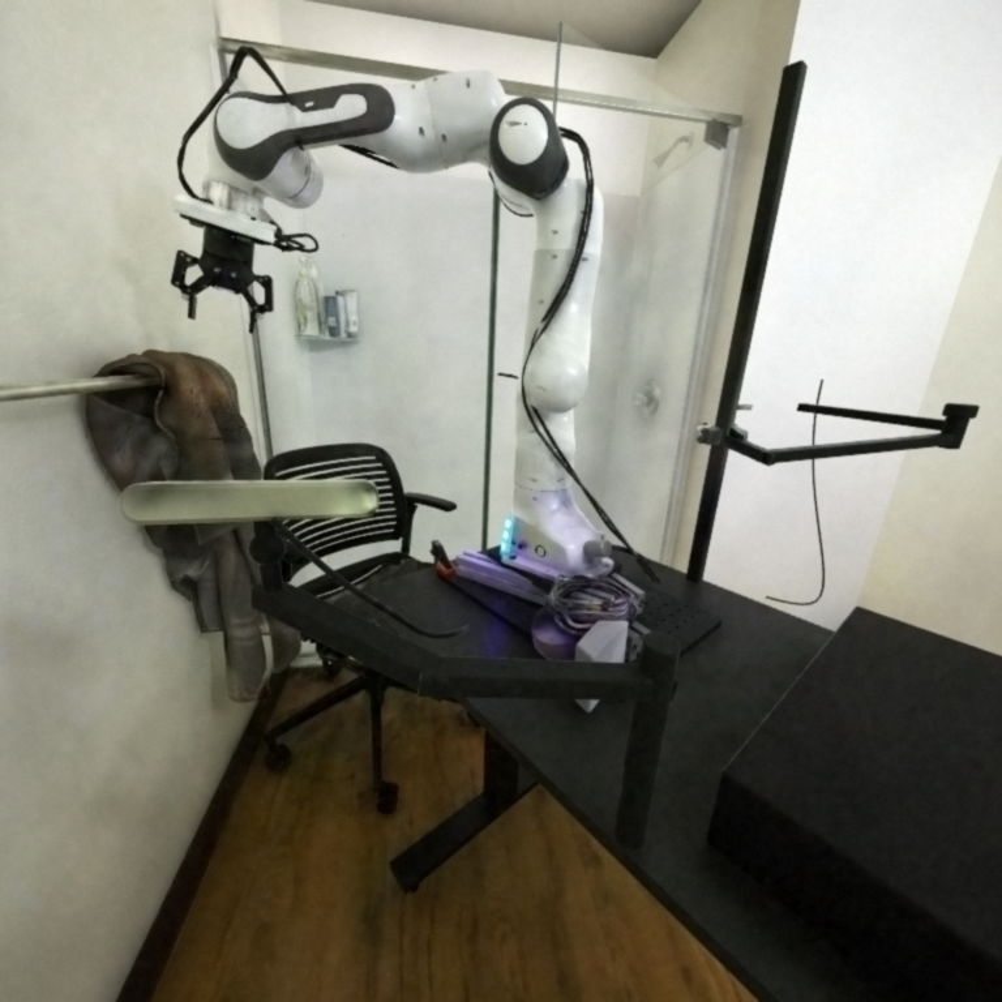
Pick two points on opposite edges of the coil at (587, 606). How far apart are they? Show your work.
Physical size ≈ 13.2 cm
Endpoints: (549, 592), (632, 623)
Size in the image = √((632 − 549)² + (623 − 592)²) = 89 px
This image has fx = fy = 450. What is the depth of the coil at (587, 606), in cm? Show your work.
Depth = focal length × physical size ÷ size in the image = 450 × 13.2 ÷ 89 = 66.7 cm
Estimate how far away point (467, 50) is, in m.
1.82
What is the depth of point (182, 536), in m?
0.89
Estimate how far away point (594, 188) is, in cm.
67.7
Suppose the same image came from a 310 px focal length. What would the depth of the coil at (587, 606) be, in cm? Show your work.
Depth = focal length × physical size ÷ size in the image = 310 × 13.2 ÷ 89 = 46.0 cm
